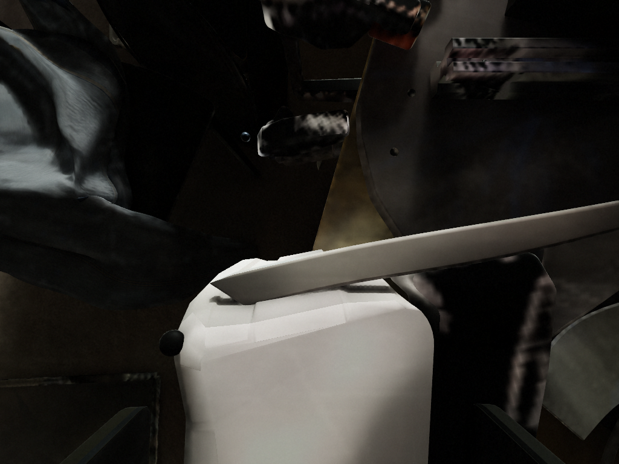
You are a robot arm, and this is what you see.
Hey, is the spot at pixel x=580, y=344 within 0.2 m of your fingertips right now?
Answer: Yes.
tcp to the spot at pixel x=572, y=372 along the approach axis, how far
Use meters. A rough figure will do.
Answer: 0.02 m.
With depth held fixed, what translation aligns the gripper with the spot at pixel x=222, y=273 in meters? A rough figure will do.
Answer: Left by 0.03 m; up by 0.04 m.
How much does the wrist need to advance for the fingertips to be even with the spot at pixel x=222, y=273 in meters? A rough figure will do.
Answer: 0.01 m.
